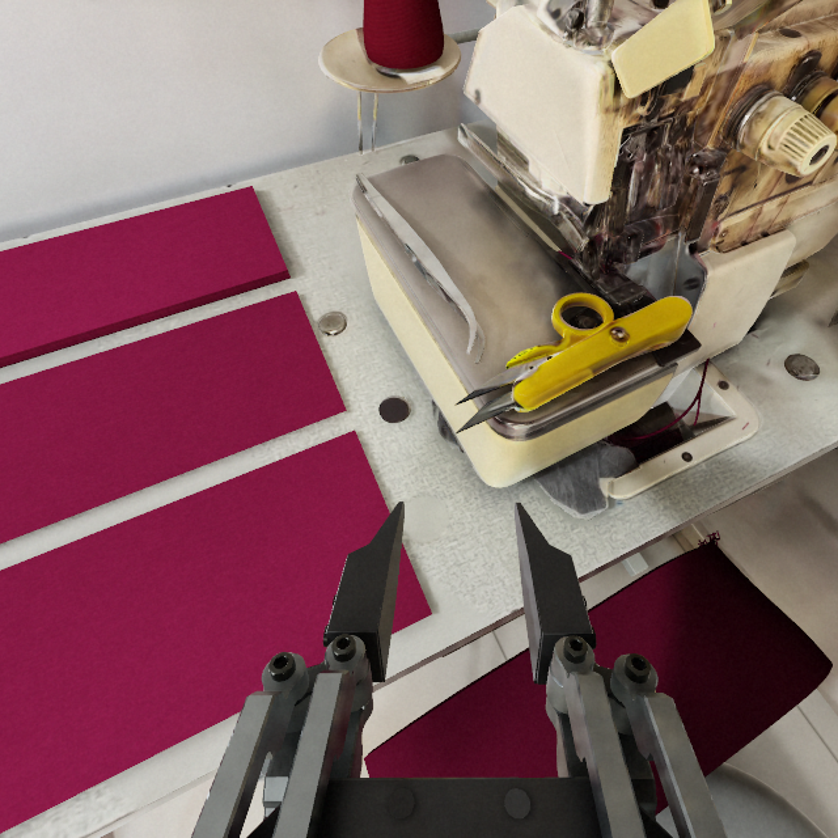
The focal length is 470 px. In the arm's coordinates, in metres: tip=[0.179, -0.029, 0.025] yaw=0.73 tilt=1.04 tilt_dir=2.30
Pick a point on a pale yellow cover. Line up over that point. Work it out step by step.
Pale yellow cover: pixel (689, 24)
Where the gripper would land: (459, 569)
Error right in the picture ≈ 0.063 m
Error up in the picture ≈ 0.101 m
Picture right, in the arm's axes = (cos(yaw), sin(yaw)) = (cos(0.73), sin(0.73)) = (0.745, 0.667)
Picture up, in the arm's axes = (-sin(yaw), cos(yaw)) = (-0.667, 0.745)
Move = error right · picture right + error up · picture up = 0.063 · (0.745, 0.667) + 0.101 · (-0.667, 0.745) = (-0.020, 0.117) m
New position = tip + move = (0.179, -0.029) + (-0.020, 0.117) = (0.159, 0.088) m
Length of the move = √((-0.020)² + 0.117²) = 0.119 m
Already lined up (within 0.02 m)? 0.119 ≥ 0.02, so no
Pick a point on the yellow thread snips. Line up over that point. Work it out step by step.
Yellow thread snips: pixel (566, 364)
Where the gripper would land: (459, 569)
Error right in the picture ≈ 0.045 m
Error up in the picture ≈ 0.061 m
Picture right, in the arm's axes = (cos(yaw), sin(yaw)) = (cos(0.73), sin(0.73)) = (0.745, 0.667)
Picture up, in the arm's axes = (-sin(yaw), cos(yaw)) = (-0.667, 0.745)
Move = error right · picture right + error up · picture up = 0.045 · (0.745, 0.667) + 0.061 · (-0.667, 0.745) = (-0.007, 0.075) m
New position = tip + move = (0.179, -0.029) + (-0.007, 0.075) = (0.172, 0.046) m
Length of the move = √((-0.007)² + 0.075²) = 0.075 m
Already lined up (within 0.02 m)? 0.075 ≥ 0.02, so no
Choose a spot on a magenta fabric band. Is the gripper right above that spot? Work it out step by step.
Magenta fabric band: pixel (43, 453)
Where the gripper would land: (459, 569)
Error right in the picture ≈ -0.254 m
Error up in the picture ≈ 0.068 m
Picture right, in the arm's axes = (cos(yaw), sin(yaw)) = (cos(0.73), sin(0.73)) = (0.745, 0.667)
Picture up, in the arm's axes = (-sin(yaw), cos(yaw)) = (-0.667, 0.745)
Move = error right · picture right + error up · picture up = -0.254 · (0.745, 0.667) + 0.068 · (-0.667, 0.745) = (-0.235, -0.119) m
New position = tip + move = (0.179, -0.029) + (-0.235, -0.119) = (-0.056, -0.148) m
Length of the move = √((-0.235)² + (-0.119)²) = 0.263 m
Lined up (within 0.02 m)? 0.263 ≥ 0.02, so no
